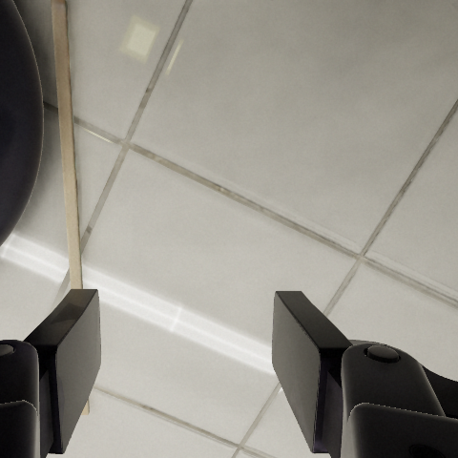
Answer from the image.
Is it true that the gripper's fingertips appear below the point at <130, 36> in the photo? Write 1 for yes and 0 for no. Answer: 1
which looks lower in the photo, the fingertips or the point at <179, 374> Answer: the point at <179, 374>
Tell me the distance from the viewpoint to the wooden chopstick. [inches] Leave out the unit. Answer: 6.4
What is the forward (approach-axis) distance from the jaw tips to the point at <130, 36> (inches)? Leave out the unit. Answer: 2.3
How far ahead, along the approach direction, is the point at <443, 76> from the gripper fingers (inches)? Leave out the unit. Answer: 2.3
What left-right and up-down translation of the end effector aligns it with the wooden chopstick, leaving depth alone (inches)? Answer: left 1.9, up 2.6
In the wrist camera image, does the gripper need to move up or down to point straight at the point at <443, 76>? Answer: up
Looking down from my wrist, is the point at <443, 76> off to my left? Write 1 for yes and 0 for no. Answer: 0
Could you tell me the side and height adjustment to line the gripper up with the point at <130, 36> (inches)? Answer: left 0.8, up 3.6
